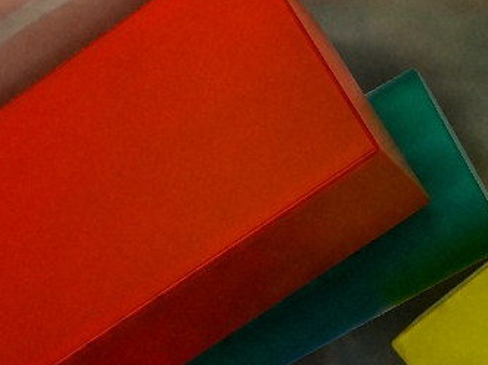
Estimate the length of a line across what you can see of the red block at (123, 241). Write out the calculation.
Actual size ~ 3.8 cm
Opposite edges: (24, 91), (198, 354)
Size in the image = sqrt((198 - 24)**2 + (354 - 91)**2) = 315 px
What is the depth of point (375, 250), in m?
0.134
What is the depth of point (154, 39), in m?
0.111
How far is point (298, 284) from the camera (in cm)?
13.1
